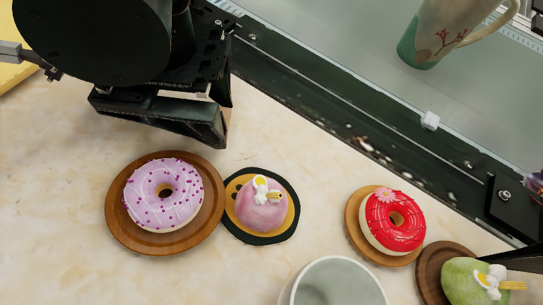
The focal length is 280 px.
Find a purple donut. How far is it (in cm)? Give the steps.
Position in the image: (153, 214)
Endpoints: (144, 165), (184, 225)
Span in the image = sqrt((184 - 144)^2 + (225 - 165)^2) = 72 px
Physical span: about 6.6 cm
Distance = focal length * physical span / span in the image = 280 * 6.6 / 72 = 25.7 cm
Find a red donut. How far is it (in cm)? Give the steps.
Position in the image: (378, 214)
Endpoints: (367, 239), (417, 203)
Span in the image = sqrt((417 - 367)^2 + (239 - 203)^2) = 62 px
Physical span: about 6.5 cm
Distance = focal length * physical span / span in the image = 280 * 6.5 / 62 = 29.4 cm
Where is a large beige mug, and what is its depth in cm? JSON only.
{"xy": [430, 44], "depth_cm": 41.6}
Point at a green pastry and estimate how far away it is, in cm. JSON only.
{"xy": [481, 281], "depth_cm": 24.8}
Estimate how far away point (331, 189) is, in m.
0.323
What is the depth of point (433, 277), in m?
0.288
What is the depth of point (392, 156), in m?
0.363
